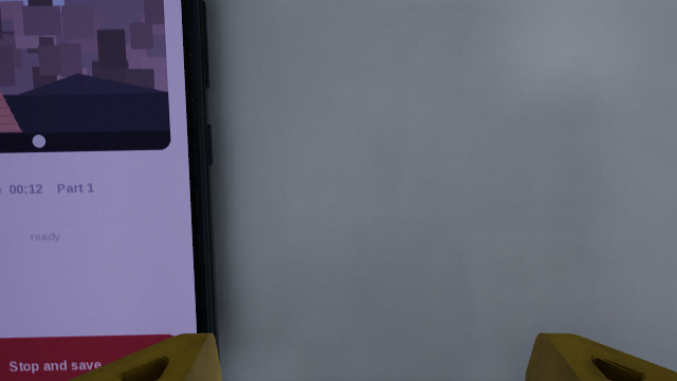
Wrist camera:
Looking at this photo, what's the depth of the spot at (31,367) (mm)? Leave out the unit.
144

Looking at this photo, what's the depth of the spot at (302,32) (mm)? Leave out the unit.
145

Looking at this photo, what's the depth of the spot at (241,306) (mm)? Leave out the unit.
152

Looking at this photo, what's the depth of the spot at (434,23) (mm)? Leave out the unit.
145

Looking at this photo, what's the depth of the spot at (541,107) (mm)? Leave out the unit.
147

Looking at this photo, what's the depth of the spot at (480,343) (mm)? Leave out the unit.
154

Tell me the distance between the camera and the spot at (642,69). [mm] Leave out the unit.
147

